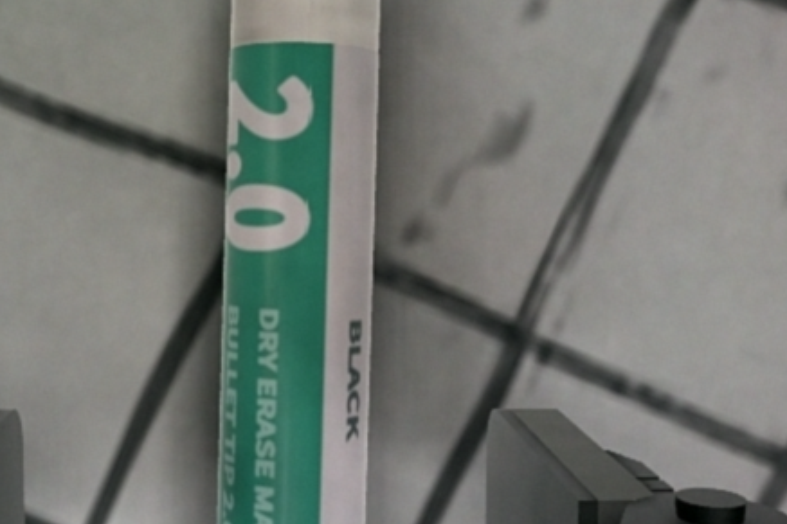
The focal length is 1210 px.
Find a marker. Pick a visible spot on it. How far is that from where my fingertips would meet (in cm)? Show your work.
Where the fingertips would meet: pixel (254, 508), depth ~ 13.1 cm
Marker: pixel (281, 15), depth ~ 12.9 cm
Forward = object depth - fingertip depth = 12.9 - 13.1 = -0.2 cm
Right of the fingertips ~ 0.3 cm
Down from the fingertips ~ -5.3 cm
Total distance = sqrt(forward**2 + right**2 + down**2) = sqrt((-0.2)**2 + 0.3**2 + (-5.3)**2) = 5.3 cm
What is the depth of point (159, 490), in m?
0.151
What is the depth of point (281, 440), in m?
0.130
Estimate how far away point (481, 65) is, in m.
0.147
